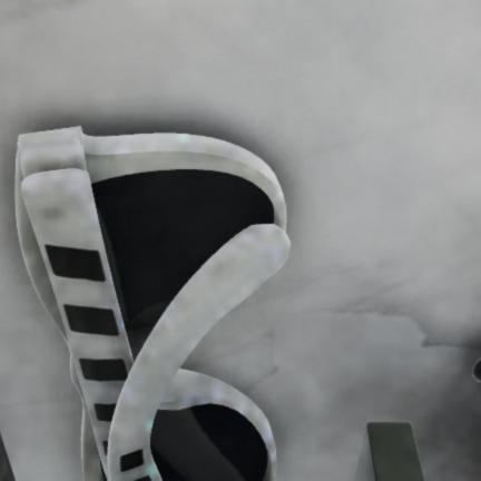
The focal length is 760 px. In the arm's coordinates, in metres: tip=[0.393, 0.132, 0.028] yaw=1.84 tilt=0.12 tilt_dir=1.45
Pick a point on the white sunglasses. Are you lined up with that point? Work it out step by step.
White sunglasses: pixel (162, 282)
Spot straight below the gripper: (172, 325)
Error right in the picture ≈ -0.002 m
Error up in the picture ≈ 0.015 m
Picture right, in the arm's axes = (cos(yaw), sin(yaw)) = (cos(1.84), sin(1.84)) = (-0.266, 0.964)
Picture up, in the arm's axes = (-sin(yaw), cos(yaw)) = (-0.964, -0.266)
Move = error right × picture right + error up × picture up = -0.002 × (-0.266, 0.964) + 0.015 × (-0.964, -0.266) = (-0.014, -0.006) m
Target = tip + move = (0.393, 0.132) + (-0.014, -0.006) = (0.379, 0.126) m
Length of the move = √((-0.014)² + (-0.006)²) = 0.015 m
Lined up (within 0.02 m)? 0.015 < 0.02, so yes
